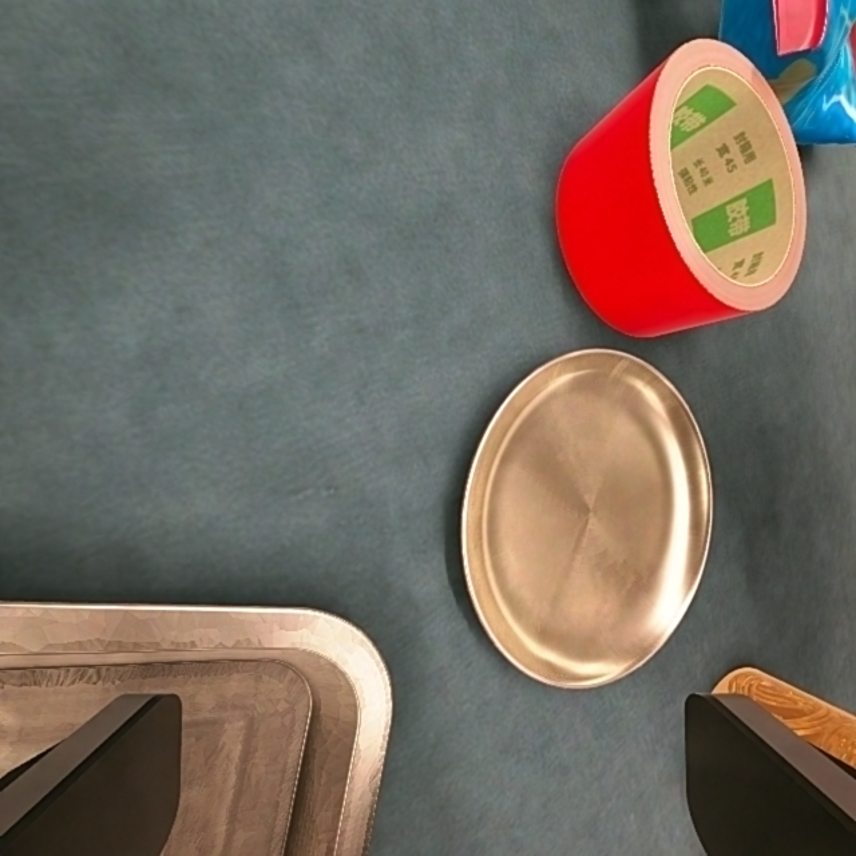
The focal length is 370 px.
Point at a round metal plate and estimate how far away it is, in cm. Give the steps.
Pixel: (563, 587)
Endpoints: (586, 349), (586, 688)
Apparent span = 688 - 349 = 339 px
Physical span ≈ 14.1 cm
Distance = focal length * physical span / apparent span = 370 * 14.1 / 339 = 15.4 cm
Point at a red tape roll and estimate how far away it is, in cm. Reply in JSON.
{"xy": [682, 167], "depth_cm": 18.1}
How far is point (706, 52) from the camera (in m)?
0.134
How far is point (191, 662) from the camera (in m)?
0.106
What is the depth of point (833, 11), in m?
0.136
